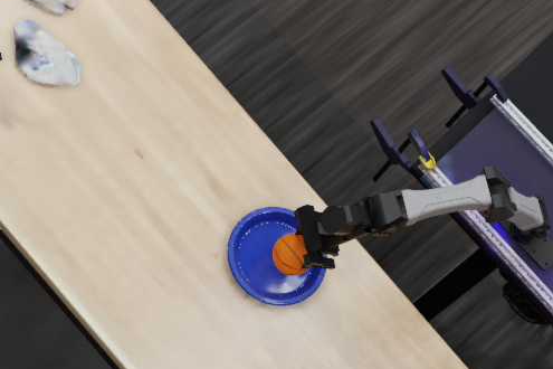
object width the crumpled napkin at (59,65): 10 cm
the crumpled napkin at (59,65) depth value: 430 cm
the crumpled napkin at (59,65) longest visible dimension: 17 cm
